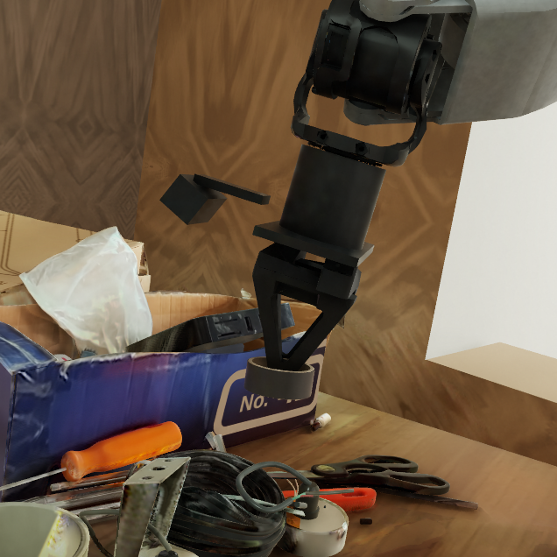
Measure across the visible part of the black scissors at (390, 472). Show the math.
True size ≈ 12.1 cm
Edges: (312, 465), (442, 478)
Size in pixels = √((442 - 312)² + (478 - 465)²) = 131 px
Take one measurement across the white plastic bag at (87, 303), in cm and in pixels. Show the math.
True size ≈ 8.5 cm
Edges: (56, 322), (138, 274)
Size in pixels = √((138 - 56)² + (322 - 274)²) = 95 px
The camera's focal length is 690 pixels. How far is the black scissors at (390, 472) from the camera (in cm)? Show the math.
Distance = focal length × true size / size in pixels = 690 × 12.1 / 131 = 63.7 cm
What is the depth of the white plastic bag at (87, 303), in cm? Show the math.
Distance = focal length × true size / size in pixels = 690 × 8.5 / 95 = 61.7 cm
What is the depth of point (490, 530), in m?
0.57
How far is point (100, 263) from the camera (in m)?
0.63
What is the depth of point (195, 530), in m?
0.42
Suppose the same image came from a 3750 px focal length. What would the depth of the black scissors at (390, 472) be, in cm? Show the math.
Distance = focal length × true size / size in pixels = 3750 × 12.1 / 131 = 346.4 cm
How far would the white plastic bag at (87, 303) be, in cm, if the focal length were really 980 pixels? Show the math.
Distance = focal length × true size / size in pixels = 980 × 8.5 / 95 = 87.7 cm
